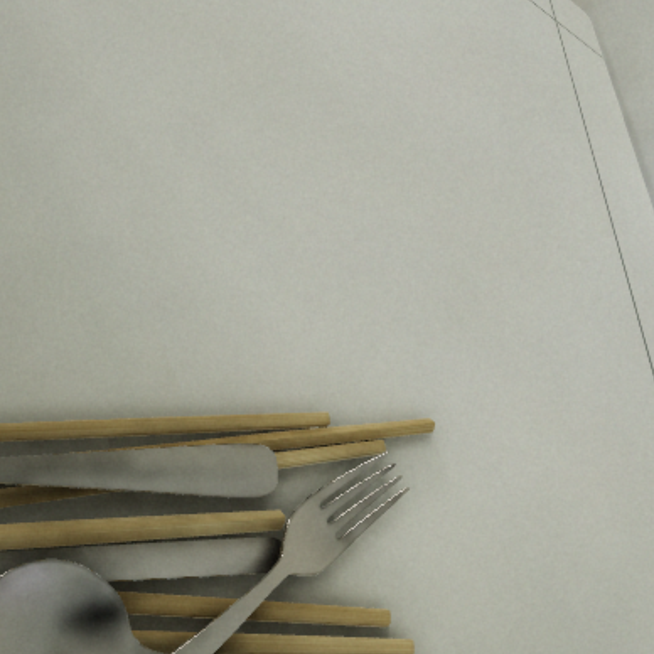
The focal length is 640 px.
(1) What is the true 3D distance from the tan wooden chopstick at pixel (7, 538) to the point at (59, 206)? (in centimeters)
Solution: 12.0 cm
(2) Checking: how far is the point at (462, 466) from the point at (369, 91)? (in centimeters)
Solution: 23.7 cm
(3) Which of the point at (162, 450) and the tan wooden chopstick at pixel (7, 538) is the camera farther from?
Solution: The point at (162, 450)
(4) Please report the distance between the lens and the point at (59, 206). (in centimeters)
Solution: 25.2 cm
